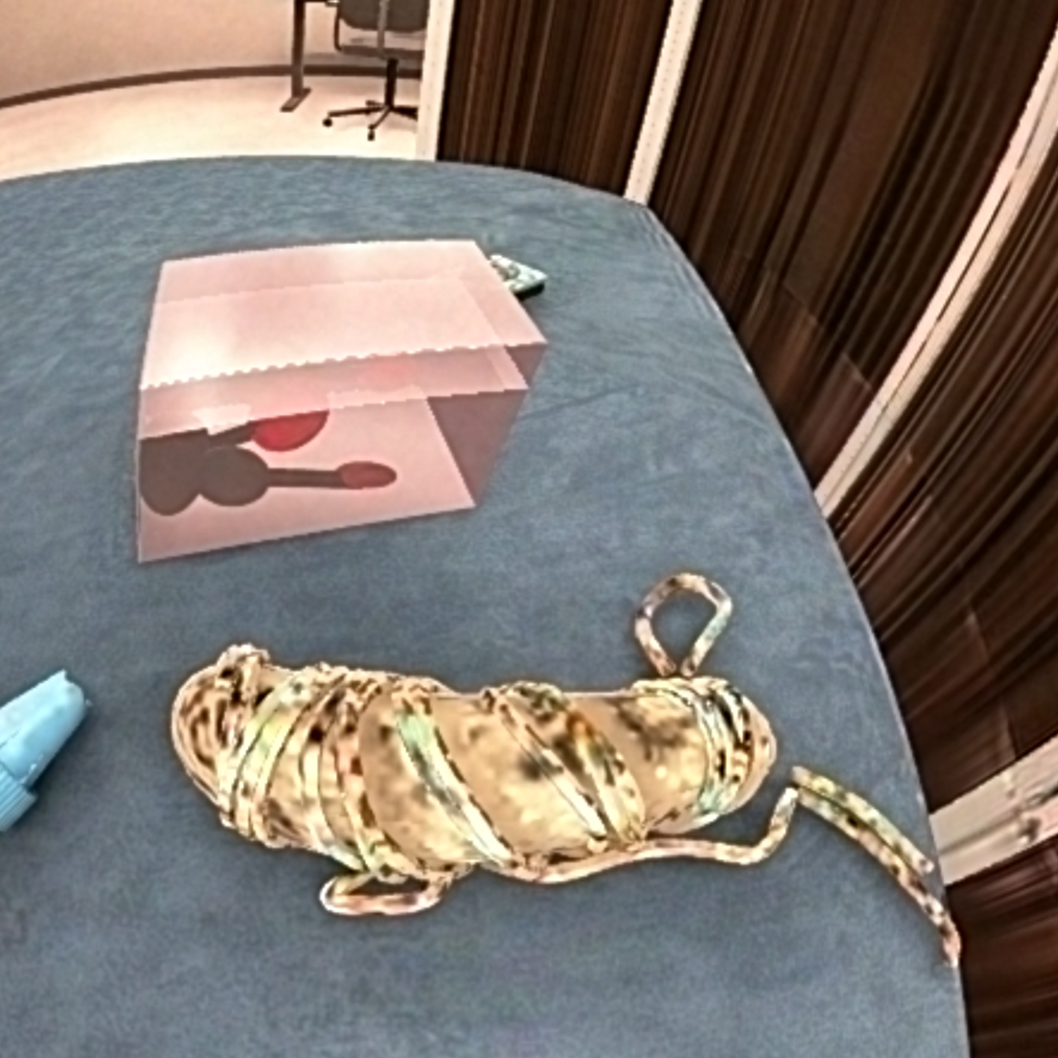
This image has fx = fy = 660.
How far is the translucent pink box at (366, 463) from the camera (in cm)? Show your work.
Real span ≈ 12.6 cm
Edge pixels: (136, 500), (503, 442)
Apparent span = √((503 - 136)² + (500 - 442)²) = 372 px
Depth = focal length × real span / apparent span = 660 × 12.6 / 372 = 22.4 cm
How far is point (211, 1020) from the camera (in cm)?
13.4
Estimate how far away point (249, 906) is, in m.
0.154
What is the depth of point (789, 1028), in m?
0.143
